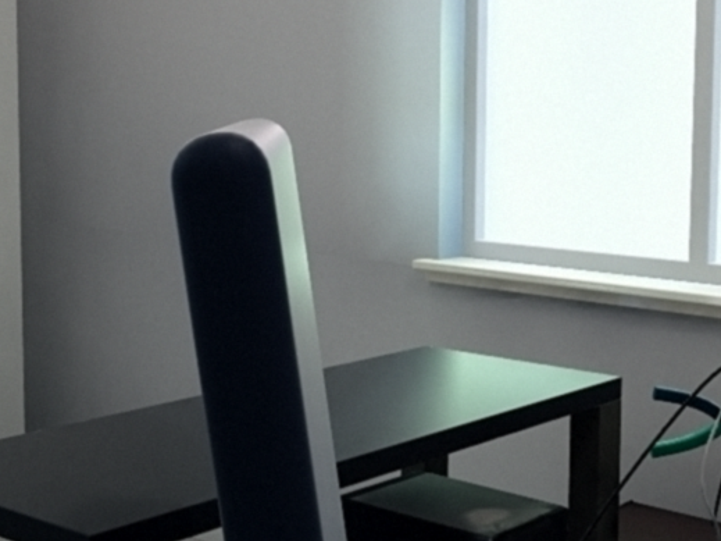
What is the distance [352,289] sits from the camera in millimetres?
2977

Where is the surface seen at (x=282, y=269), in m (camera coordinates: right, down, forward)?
(-0.054, -0.001, 0.950)

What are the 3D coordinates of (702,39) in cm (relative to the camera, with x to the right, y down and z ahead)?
(61.6, -41.6, 242.4)

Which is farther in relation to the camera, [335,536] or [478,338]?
[478,338]

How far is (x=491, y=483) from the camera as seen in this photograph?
2761mm

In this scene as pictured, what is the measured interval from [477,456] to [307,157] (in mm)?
763

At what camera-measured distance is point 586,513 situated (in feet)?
7.04

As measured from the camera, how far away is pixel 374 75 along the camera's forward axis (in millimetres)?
2874

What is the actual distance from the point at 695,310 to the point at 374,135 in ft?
2.74

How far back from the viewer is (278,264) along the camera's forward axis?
0.94 meters

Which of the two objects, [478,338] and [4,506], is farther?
[478,338]

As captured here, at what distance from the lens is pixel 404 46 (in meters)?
2.81

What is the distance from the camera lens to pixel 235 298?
929 mm

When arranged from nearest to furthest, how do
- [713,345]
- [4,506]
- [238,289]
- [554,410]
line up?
1. [238,289]
2. [4,506]
3. [554,410]
4. [713,345]

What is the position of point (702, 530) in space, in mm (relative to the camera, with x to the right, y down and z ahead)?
(595, 452, 2366)

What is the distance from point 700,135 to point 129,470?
1.29 metres

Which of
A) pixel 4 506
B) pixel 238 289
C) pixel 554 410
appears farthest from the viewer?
pixel 554 410

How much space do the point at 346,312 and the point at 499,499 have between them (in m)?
0.92

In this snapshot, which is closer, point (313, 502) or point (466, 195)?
point (313, 502)

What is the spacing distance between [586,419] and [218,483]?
1256 mm

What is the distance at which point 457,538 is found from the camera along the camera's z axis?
2008 millimetres

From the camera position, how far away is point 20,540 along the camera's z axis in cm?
148.1

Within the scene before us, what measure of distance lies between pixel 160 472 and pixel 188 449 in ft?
0.33
